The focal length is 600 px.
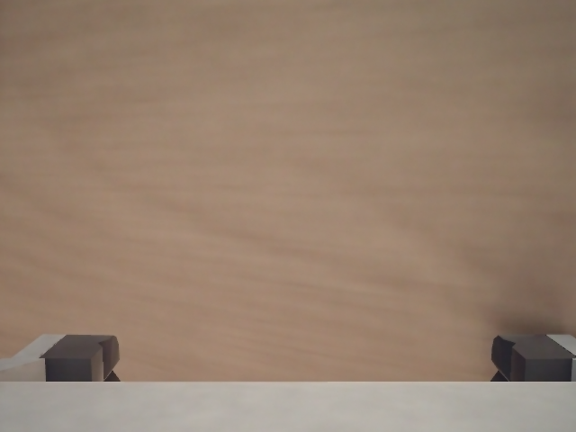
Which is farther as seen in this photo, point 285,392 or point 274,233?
point 274,233

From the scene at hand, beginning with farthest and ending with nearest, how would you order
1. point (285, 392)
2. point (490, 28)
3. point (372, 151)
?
point (372, 151)
point (490, 28)
point (285, 392)

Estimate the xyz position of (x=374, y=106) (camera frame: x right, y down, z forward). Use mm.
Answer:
(17, -22, 121)

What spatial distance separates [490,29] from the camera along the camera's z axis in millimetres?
104

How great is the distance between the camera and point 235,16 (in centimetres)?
12.7

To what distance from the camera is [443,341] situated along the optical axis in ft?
0.46

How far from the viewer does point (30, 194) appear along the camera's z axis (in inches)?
7.66

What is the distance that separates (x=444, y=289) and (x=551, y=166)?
0.04 metres

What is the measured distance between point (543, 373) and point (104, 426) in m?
0.08

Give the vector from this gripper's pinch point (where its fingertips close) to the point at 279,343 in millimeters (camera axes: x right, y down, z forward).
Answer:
(-6, 3, 41)

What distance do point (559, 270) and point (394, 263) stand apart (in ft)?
0.11

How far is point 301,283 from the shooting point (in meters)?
0.15

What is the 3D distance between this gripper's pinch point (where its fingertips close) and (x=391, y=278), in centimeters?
2.9

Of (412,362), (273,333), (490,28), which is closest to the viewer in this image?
(490,28)

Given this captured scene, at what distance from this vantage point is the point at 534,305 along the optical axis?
124mm

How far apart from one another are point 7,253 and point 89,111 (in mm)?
85

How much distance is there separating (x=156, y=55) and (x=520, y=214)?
0.292ft

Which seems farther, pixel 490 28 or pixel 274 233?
pixel 274 233

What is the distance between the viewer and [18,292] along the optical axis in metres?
0.23

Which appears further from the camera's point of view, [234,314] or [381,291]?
[234,314]

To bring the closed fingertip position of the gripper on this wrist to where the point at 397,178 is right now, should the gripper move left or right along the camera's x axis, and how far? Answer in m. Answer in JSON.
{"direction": "right", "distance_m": 0.019}

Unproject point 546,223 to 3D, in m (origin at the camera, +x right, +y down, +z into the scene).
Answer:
(0.049, 0.001, 0.115)

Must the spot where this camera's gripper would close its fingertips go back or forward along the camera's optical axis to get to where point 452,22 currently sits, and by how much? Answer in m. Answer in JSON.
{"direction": "back", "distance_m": 0.021}

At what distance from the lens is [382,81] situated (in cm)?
11.8

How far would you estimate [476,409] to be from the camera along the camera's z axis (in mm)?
64

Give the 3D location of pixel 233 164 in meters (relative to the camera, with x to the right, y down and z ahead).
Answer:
(-0.013, -0.013, 0.146)

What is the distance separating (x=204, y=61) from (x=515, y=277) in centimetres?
8.2
